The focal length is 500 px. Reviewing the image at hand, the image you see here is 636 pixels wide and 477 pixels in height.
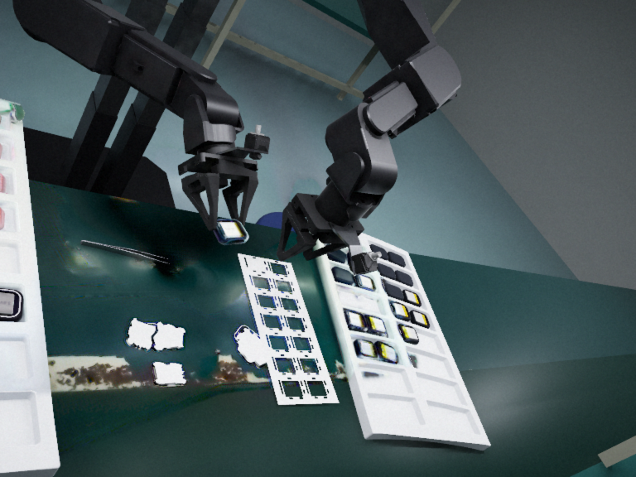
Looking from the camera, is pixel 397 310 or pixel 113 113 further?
pixel 113 113

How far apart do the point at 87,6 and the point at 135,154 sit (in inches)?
22.33

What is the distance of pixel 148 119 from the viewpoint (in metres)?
1.203

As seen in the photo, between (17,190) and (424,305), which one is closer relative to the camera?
(17,190)

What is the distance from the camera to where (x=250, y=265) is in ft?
2.857

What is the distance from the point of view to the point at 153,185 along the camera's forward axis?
5.358 feet

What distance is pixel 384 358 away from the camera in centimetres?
88.4

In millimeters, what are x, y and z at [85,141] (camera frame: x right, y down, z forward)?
(-552, -231, 1185)

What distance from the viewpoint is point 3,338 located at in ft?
1.586

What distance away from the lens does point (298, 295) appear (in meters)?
0.893

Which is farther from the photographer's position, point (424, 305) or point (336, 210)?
point (424, 305)

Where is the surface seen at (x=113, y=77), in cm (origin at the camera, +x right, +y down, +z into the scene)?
(-44.7, -35.3, 109.1)

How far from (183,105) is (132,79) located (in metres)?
0.099

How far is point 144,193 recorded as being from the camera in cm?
158.1

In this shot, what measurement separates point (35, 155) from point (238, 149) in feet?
3.328

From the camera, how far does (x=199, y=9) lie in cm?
104.6

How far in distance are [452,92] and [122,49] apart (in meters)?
0.517
